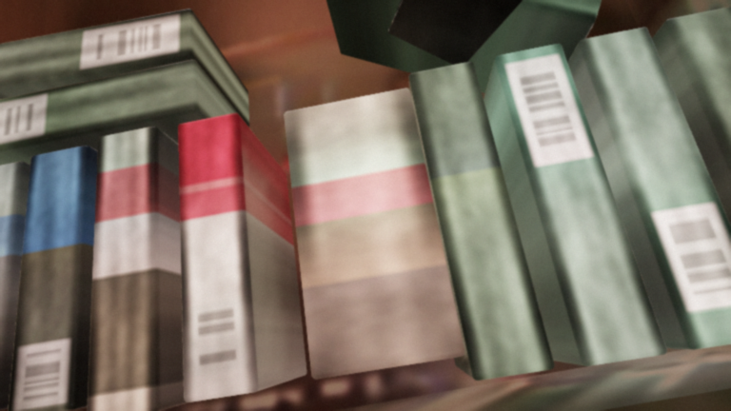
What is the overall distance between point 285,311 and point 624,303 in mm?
100

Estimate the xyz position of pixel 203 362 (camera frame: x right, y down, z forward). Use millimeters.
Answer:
(-43, 41, 114)

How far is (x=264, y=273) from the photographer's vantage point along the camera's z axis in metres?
0.13

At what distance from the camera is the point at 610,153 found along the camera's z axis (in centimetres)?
12.3

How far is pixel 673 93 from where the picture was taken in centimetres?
12.1

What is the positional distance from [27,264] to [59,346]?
0.092ft

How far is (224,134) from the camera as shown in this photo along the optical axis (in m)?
0.13

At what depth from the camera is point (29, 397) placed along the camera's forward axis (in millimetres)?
117

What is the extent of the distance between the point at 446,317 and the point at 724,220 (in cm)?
7.4

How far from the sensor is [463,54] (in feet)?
0.47

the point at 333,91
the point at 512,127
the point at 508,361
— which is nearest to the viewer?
the point at 508,361

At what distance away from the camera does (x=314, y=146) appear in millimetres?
131

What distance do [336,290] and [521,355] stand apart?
0.05m

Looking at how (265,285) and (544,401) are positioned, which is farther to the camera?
(265,285)

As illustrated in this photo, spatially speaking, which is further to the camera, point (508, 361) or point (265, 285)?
point (265, 285)

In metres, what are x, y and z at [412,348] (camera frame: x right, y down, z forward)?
(0.012, 0.037, 0.111)

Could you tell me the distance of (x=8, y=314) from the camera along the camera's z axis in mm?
125
